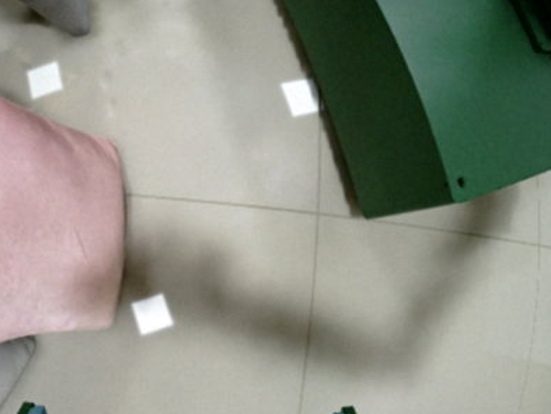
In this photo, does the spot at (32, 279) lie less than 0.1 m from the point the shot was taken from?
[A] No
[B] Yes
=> [A]
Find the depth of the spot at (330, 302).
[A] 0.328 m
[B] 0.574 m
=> [B]
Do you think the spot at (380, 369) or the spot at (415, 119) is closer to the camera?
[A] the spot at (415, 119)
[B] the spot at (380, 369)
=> [A]
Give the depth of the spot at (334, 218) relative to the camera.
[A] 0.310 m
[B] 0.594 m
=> [B]
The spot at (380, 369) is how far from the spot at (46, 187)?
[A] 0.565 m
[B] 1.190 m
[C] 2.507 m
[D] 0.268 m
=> [A]
